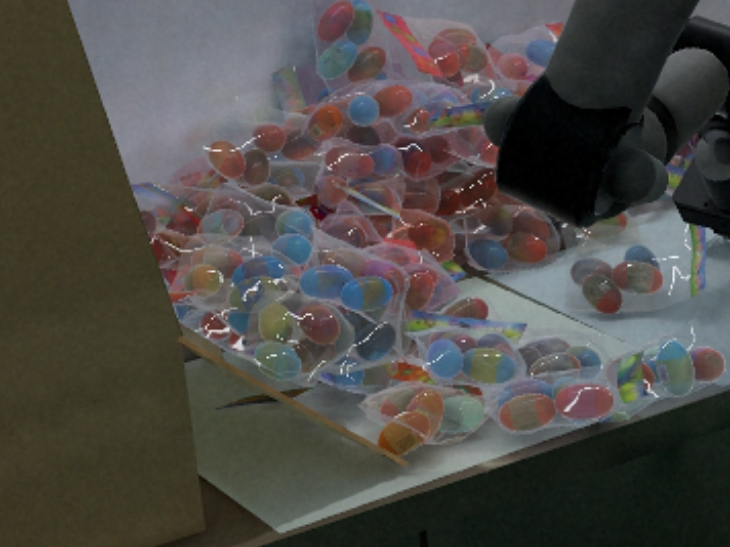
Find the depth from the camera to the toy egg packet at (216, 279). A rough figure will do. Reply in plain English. From the viewpoint of this photo, the toy egg packet at (216, 279) is 180 cm away.
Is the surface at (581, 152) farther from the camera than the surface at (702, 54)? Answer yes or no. No.
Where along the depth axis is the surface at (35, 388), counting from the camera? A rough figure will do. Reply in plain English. The estimated depth of the surface at (35, 388) from the camera is 149 cm.
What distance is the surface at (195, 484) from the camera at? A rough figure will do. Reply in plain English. The camera's distance to the surface at (195, 484) comes out to 158 cm.
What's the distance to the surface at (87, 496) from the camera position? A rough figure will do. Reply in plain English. The camera is separated from the surface at (87, 496) by 153 cm.
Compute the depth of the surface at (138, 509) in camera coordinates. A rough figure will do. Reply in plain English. The depth of the surface at (138, 509) is 156 cm.
